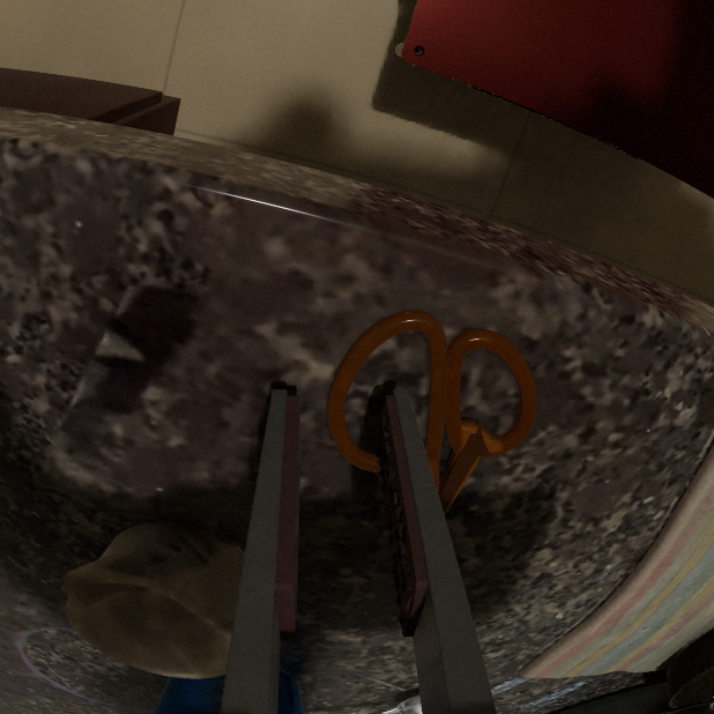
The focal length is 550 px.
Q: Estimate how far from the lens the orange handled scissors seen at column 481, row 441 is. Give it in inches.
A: roughly 6in
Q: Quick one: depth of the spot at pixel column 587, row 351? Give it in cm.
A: roughly 14cm
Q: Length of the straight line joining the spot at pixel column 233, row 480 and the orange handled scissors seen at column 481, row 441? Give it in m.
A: roughly 0.07m
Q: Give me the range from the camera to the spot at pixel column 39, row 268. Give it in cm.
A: roughly 12cm
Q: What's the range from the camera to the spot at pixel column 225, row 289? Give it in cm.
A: roughly 13cm
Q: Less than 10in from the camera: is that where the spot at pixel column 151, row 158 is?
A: yes
